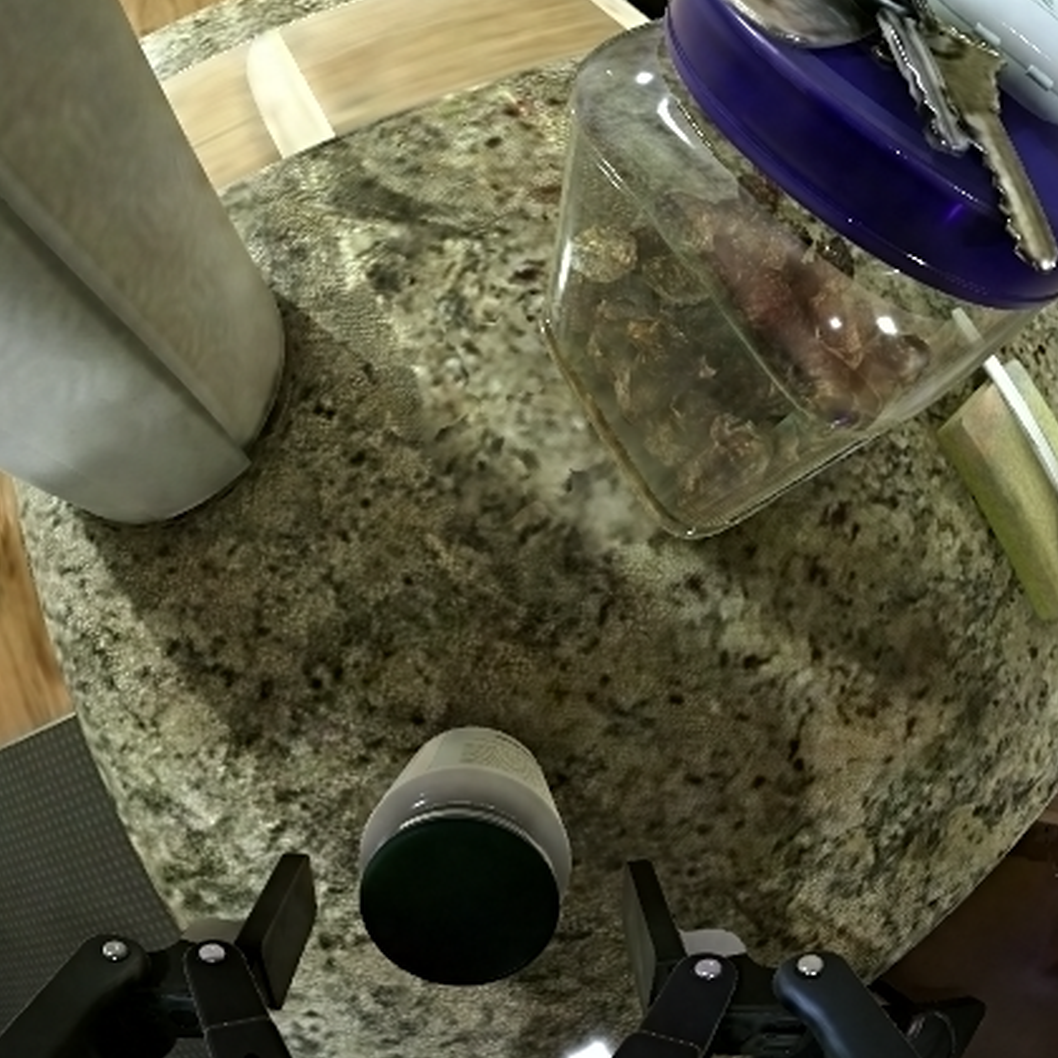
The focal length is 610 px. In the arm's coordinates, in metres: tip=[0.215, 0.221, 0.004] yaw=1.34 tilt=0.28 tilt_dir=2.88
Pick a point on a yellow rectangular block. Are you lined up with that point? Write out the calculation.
Yellow rectangular block: at (1029, 510)
Spot straight below the gripper: (476, 811)
Error right in the picture ≈ 0.251 m
Error up in the picture ≈ 0.099 m
Picture right, in the arm's axes = (cos(yaw), sin(yaw)) = (cos(1.34), sin(1.34)) = (0.229, 0.973)
Picture up, in the arm's axes = (-sin(yaw), cos(yaw)) = (-0.973, 0.229)
Move = error right · picture right + error up · picture up = 0.251 · (0.229, 0.973) + 0.099 · (-0.973, 0.229) = (-0.039, 0.267) m
Target = tip + move = (0.215, 0.221) + (-0.039, 0.267) = (0.176, 0.488) m
Distance to move = √((-0.039)² + 0.267²) = 0.270 m
Lined up (within 0.02 m)? 0.270 ≥ 0.02, so no
